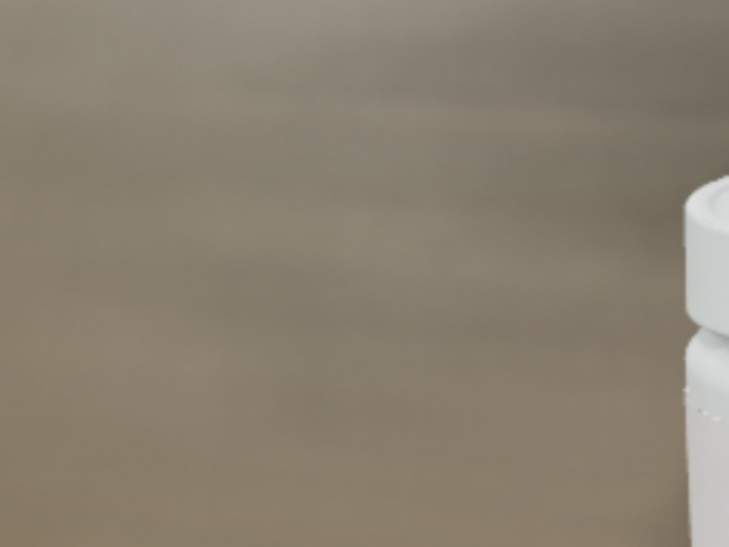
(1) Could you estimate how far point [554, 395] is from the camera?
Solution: Approximately 488 millimeters.
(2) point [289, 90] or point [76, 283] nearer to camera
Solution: Point [76, 283].
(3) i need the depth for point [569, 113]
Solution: Approximately 646 millimeters.
